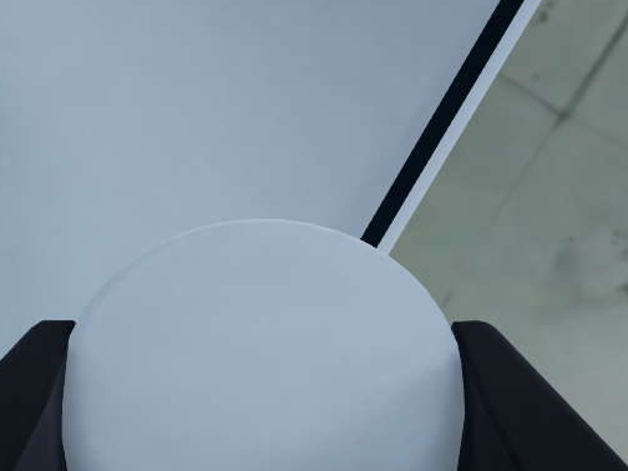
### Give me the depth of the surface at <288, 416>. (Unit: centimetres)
I'd estimate 10.2 centimetres.

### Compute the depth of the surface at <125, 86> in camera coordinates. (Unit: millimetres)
Looks like 313 millimetres.

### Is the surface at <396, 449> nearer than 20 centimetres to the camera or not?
yes

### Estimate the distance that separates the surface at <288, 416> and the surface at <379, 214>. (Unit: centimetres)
About 21.4 centimetres.

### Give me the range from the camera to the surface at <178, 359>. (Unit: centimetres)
Depth: 10.5 centimetres.

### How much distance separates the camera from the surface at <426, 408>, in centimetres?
The camera is 10.3 centimetres from the surface at <426, 408>.

